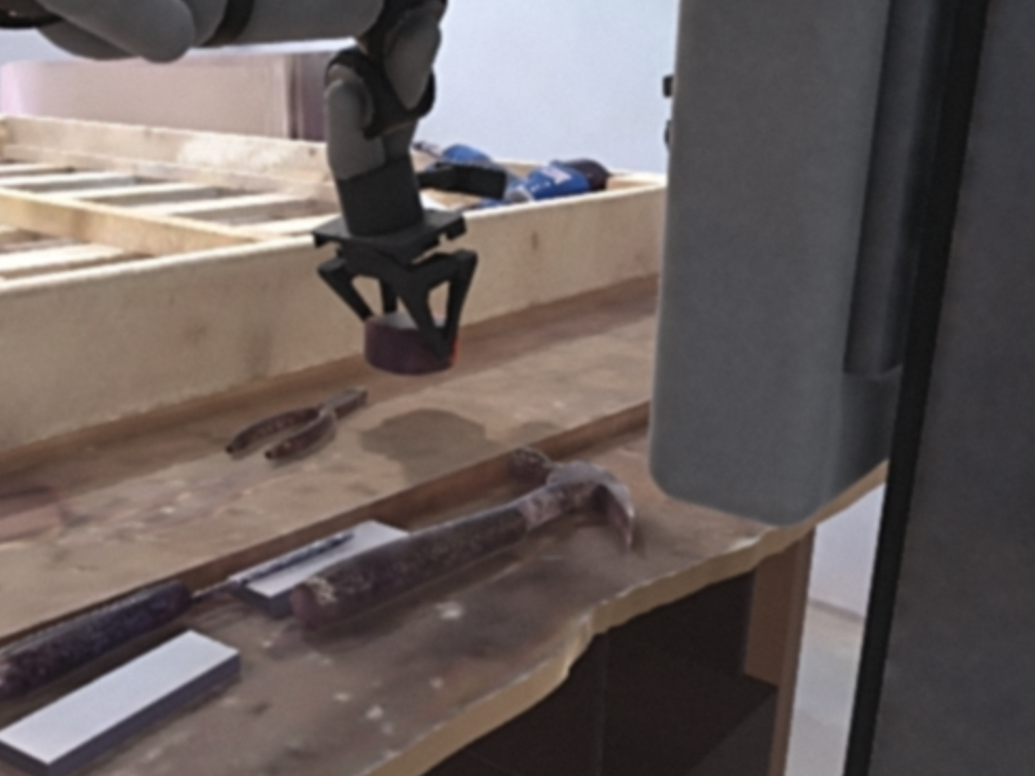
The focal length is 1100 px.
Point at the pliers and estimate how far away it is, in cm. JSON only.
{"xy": [341, 402], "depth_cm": 83.7}
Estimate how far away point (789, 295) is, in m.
0.484
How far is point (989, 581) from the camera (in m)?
0.497
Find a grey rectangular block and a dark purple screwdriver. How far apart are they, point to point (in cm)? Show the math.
Grey rectangular block: pixel (158, 690), depth ≈ 49.1 cm
Dark purple screwdriver: pixel (7, 676), depth ≈ 48.6 cm
Gap across the image ≈ 6.6 cm
Depth gap = 49.1 - 48.6 = 0.5 cm
Distance = sqrt(gap across the image^2 + depth gap^2) = sqrt(6.6^2 + 0.5^2) = 6.6 cm
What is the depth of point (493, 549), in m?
0.645
